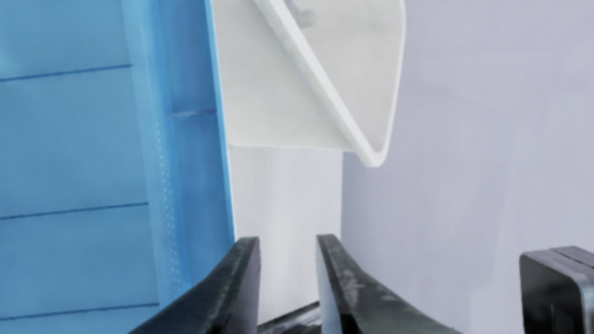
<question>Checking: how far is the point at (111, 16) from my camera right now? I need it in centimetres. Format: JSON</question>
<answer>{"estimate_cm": 15.4}</answer>
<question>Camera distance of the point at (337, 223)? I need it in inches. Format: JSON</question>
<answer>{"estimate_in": 32.9}</answer>
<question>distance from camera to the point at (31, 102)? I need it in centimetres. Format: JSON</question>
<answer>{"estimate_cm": 15.7}</answer>
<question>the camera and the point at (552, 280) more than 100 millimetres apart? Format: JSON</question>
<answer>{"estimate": true}</answer>
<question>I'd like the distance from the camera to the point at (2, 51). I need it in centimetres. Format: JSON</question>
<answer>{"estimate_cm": 15.6}</answer>
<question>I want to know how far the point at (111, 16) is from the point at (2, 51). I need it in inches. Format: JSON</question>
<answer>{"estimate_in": 1.5}</answer>
